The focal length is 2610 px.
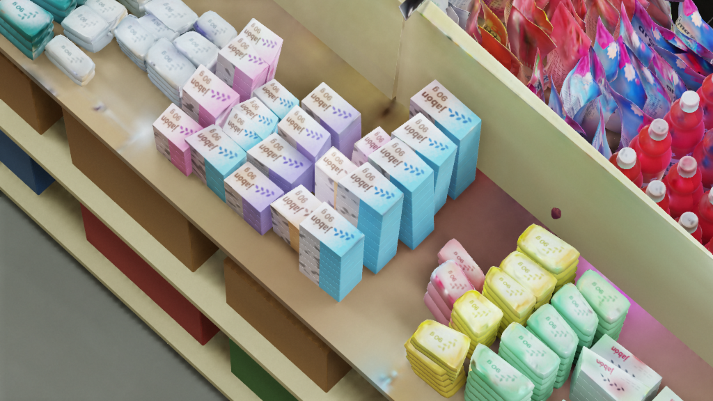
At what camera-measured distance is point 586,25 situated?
15.433 ft

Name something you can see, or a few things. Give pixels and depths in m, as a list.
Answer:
- blue pouch (585, 87): 4.557 m

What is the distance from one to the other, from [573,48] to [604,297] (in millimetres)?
484

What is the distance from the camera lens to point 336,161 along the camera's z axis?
4503 mm

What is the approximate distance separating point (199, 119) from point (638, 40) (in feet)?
2.567

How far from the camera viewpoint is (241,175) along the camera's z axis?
4526 mm

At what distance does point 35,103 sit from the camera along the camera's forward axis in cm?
496.4

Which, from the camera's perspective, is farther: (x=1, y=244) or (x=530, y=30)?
(x=1, y=244)

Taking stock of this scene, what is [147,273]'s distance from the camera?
5228 millimetres

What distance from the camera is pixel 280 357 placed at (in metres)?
4.909

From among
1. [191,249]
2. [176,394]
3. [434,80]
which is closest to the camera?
[434,80]

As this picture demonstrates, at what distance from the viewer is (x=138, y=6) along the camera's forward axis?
4718mm

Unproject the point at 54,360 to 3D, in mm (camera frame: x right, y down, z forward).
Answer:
(-625, 332, 5404)

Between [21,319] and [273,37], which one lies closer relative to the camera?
[273,37]

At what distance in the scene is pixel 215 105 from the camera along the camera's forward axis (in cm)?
454.4

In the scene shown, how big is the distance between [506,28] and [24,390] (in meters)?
1.332

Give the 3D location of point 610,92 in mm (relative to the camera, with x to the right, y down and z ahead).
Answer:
(449, -190, 4607)

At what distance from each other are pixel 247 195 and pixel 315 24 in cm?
39.6
